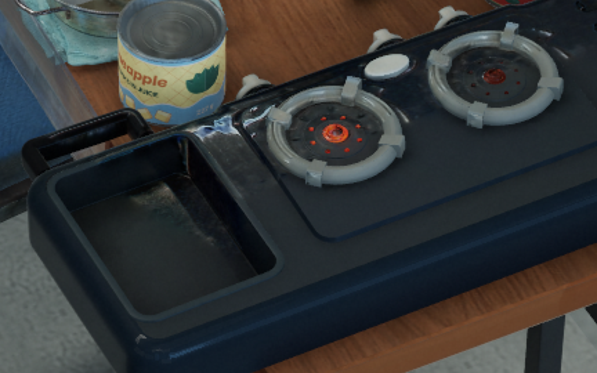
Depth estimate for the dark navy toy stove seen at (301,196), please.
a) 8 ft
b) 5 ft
a

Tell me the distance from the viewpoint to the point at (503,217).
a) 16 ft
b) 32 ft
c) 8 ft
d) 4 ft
c

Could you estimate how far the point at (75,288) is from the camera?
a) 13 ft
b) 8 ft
b

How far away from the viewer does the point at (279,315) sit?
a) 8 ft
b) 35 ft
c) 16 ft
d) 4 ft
a

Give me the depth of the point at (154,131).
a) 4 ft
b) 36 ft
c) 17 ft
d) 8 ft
d

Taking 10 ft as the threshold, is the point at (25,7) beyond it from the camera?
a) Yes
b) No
b

